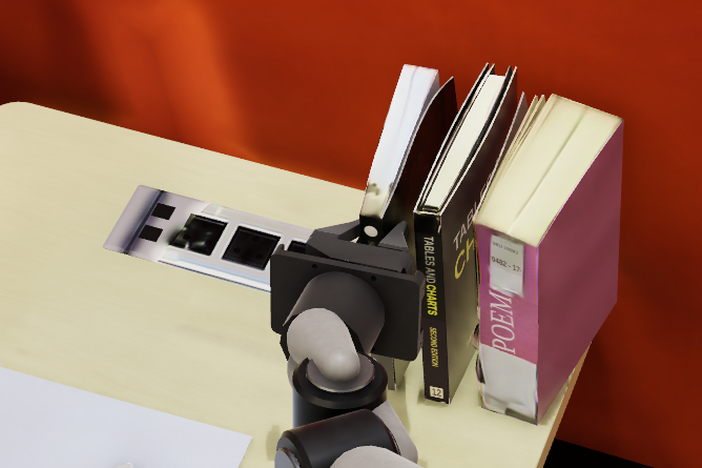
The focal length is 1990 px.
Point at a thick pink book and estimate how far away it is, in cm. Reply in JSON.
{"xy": [534, 201], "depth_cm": 132.2}
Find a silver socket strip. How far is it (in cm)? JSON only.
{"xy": [172, 216], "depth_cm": 159.2}
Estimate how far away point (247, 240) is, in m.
1.57
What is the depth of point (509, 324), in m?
1.37
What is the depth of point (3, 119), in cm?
168.0
